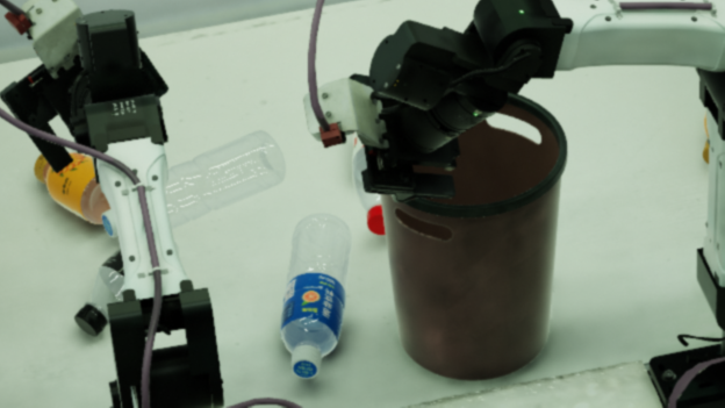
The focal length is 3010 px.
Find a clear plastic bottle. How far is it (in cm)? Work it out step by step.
Pixel: (302, 303)
Opposite edges: (285, 281), (346, 289)
Span in the image = sqrt((346 - 285)^2 + (289 - 281)^2) = 62 px
Actual span: about 6.6 cm
Distance = focal length * actual span / span in the image = 3010 * 6.6 / 62 = 320.4 cm
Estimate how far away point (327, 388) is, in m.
3.142
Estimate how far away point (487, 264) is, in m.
3.016
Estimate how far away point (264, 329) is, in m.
3.217
